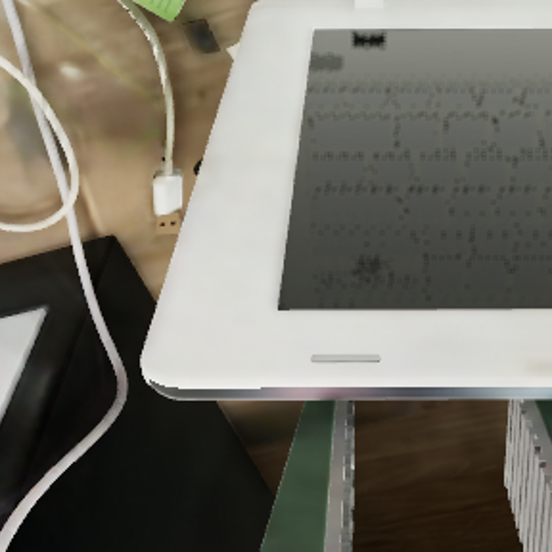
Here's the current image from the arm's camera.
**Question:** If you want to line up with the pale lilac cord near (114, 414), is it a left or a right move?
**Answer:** left

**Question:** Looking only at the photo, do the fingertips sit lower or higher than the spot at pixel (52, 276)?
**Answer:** lower

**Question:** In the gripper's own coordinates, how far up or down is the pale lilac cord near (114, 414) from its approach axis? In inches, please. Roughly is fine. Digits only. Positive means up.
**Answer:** -3

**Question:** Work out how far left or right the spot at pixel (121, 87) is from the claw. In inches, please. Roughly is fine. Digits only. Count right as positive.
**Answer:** -4

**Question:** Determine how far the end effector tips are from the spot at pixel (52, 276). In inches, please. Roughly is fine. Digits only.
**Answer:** 10

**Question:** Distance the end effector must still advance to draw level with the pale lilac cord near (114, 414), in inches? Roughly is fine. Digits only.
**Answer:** 5

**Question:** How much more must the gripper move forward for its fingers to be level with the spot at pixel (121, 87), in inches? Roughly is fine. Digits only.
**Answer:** 8

